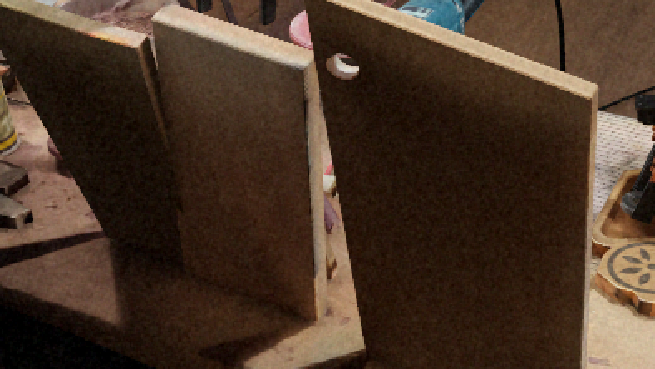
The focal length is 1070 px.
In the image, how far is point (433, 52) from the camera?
0.743 meters

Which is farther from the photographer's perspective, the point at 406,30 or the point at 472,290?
the point at 472,290

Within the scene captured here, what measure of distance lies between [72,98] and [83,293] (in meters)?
0.248

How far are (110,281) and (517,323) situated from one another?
1.578 feet

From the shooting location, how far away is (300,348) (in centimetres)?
106.8

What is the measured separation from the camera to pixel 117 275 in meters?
1.178

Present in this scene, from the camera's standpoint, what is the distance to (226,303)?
112.9cm

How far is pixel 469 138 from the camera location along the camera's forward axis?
2.565 ft

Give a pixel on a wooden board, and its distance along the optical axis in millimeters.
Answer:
[270, 258], 1052 millimeters

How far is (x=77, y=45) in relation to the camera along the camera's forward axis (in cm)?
92.7

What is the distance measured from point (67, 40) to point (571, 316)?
48.7 centimetres

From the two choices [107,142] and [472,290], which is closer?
[472,290]

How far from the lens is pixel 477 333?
3.064 feet

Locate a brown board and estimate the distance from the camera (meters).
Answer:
(511, 210), 0.810 meters

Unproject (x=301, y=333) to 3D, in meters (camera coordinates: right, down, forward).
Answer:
(-0.026, 0.151, 1.085)

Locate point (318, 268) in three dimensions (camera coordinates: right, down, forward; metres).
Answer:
(-0.009, 0.081, 1.035)

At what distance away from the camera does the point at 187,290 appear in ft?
3.773

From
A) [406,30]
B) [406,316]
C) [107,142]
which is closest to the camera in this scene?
[406,30]

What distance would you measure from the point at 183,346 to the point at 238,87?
32.6 centimetres
